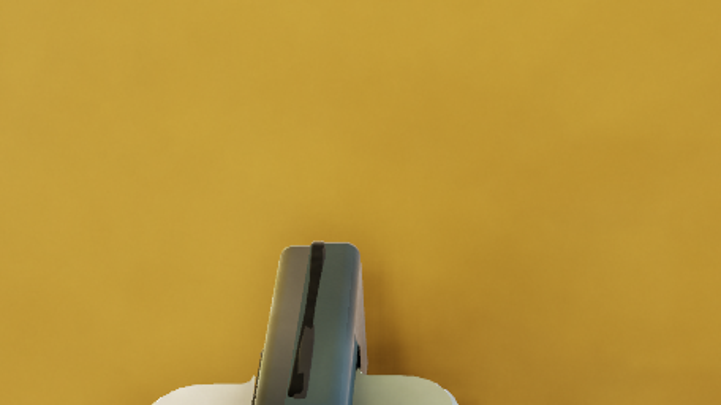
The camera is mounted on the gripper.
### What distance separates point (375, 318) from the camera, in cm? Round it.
~18 cm

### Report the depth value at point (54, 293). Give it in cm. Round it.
~22 cm

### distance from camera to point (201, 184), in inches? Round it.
~8 in

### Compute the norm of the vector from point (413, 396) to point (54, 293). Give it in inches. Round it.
~4 in

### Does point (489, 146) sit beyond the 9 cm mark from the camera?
Yes

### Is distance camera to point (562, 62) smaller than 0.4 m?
Yes

